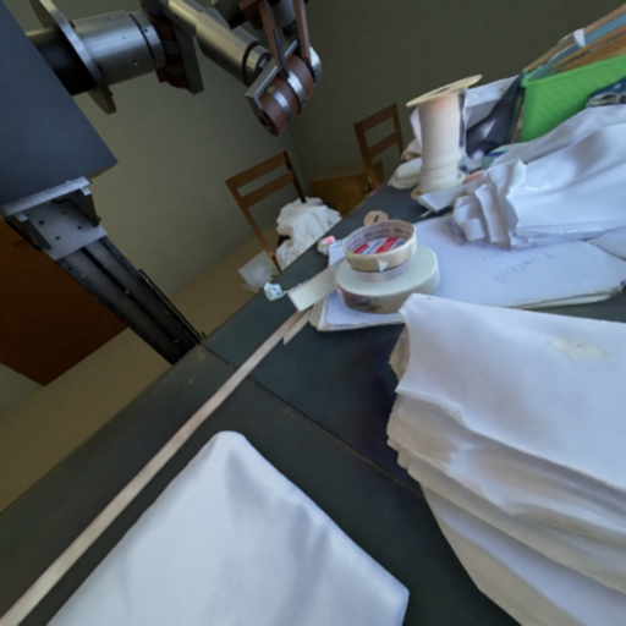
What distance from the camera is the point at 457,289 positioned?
274mm

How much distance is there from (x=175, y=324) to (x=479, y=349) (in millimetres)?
1025

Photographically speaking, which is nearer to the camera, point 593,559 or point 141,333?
point 593,559

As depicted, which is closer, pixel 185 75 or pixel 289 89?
pixel 289 89

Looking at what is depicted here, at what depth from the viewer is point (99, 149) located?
49.2 centimetres

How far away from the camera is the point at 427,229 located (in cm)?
38.2

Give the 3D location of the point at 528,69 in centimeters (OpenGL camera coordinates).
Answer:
(38.4, 43.4, -43.0)

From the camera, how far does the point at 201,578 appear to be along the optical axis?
153 mm

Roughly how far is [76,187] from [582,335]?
0.776 metres

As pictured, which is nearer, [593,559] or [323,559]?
[593,559]

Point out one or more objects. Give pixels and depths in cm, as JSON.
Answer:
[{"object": "long measuring tape", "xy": [56, 574], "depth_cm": 19.5}, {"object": "adhesive tape roll", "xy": [396, 258], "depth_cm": 25.1}, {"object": "large white spool", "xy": [444, 147], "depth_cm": 44.5}]

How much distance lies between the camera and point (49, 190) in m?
0.461

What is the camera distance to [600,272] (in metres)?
0.228

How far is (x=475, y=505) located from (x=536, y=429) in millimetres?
50

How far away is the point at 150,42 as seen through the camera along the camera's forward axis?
52.2cm

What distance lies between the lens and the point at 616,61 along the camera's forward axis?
13.90 inches

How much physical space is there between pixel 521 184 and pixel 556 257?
0.128 metres

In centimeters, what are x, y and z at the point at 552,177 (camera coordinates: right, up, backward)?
(31.3, 17.7, -31.6)
